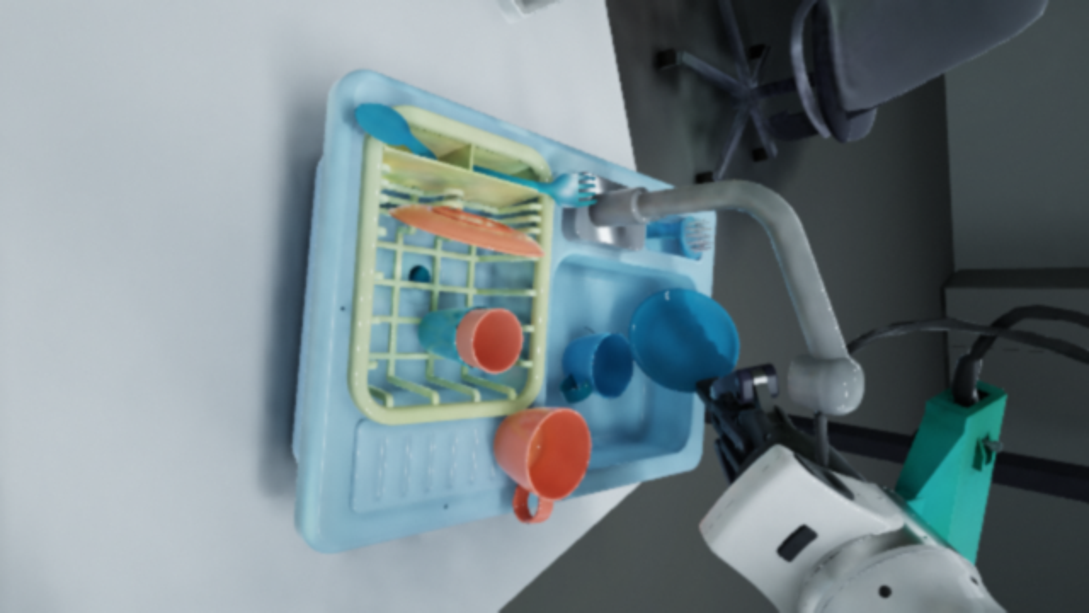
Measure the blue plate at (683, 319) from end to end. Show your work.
Physical span: about 8.9 cm
Endpoints: (654, 293), (706, 378)
Span in pixels = sqrt((706 - 654)^2 + (378 - 293)^2) = 100 px
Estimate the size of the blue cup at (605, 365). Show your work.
Physical span: about 6.6 cm
Endpoints: (563, 370), (634, 363)
Span in pixels = sqrt((634 - 563)^2 + (370 - 363)^2) = 71 px
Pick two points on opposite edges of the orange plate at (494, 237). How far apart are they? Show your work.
Physical span: about 9.1 cm
Endpoints: (395, 207), (542, 249)
Span in pixels = sqrt((542 - 395)^2 + (249 - 207)^2) = 153 px
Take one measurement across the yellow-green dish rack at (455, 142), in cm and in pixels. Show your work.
Physical span: about 18.1 cm
Endpoints: (442, 420), (462, 122)
Span in pixels = sqrt((462 - 442)^2 + (420 - 122)^2) = 299 px
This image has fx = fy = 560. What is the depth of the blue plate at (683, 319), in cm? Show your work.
Distance = focal length * physical span / span in pixels = 560 * 8.9 / 100 = 49.8 cm
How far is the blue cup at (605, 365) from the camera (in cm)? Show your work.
Distance = focal length * physical span / span in pixels = 560 * 6.6 / 71 = 52.1 cm
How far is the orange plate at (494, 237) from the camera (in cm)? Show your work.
Distance = focal length * physical span / span in pixels = 560 * 9.1 / 153 = 33.3 cm
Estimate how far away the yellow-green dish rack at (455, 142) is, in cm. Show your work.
Distance = focal length * physical span / span in pixels = 560 * 18.1 / 299 = 33.9 cm
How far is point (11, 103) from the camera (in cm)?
28.5
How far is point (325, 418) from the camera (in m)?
0.299
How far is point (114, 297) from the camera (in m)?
0.316
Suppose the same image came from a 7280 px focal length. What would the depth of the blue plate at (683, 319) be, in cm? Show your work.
Distance = focal length * physical span / span in pixels = 7280 * 8.9 / 100 = 647.9 cm
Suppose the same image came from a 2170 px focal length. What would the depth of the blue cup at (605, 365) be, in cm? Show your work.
Distance = focal length * physical span / span in pixels = 2170 * 6.6 / 71 = 201.7 cm
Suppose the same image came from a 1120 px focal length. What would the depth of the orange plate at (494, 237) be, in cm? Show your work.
Distance = focal length * physical span / span in pixels = 1120 * 9.1 / 153 = 66.6 cm
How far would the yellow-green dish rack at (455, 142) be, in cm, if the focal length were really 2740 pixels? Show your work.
Distance = focal length * physical span / span in pixels = 2740 * 18.1 / 299 = 165.9 cm
